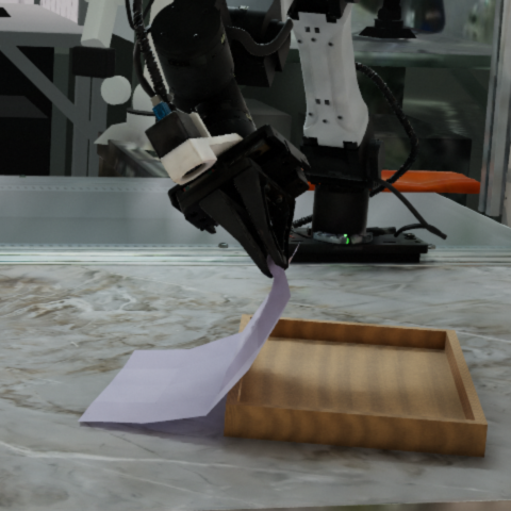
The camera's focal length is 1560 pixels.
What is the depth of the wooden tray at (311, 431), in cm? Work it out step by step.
Real size ≈ 18.2 cm
Edge pixels: (235, 419), (486, 439)
Size in pixels = √((486 - 235)² + (439 - 419)²) = 252 px
Depth = focal length × real size / size in pixels = 1560 × 18.2 / 252 = 112.7 cm
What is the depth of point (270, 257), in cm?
120.8
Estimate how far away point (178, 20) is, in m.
1.24
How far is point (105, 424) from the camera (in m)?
1.16
